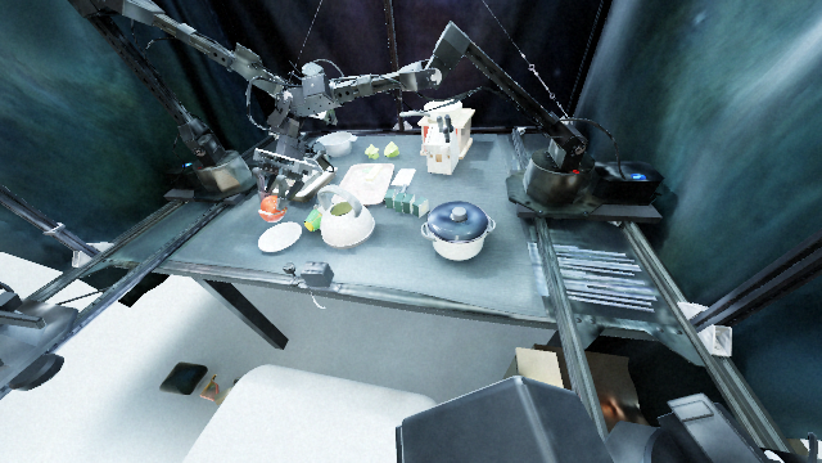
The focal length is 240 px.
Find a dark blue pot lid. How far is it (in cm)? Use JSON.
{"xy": [442, 224], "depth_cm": 46.3}
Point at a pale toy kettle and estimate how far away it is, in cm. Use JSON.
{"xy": [346, 228], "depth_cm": 51.5}
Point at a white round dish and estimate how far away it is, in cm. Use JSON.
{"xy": [289, 232], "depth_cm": 59.9}
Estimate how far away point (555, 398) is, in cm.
6.7
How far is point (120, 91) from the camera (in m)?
0.68
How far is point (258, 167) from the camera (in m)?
0.53
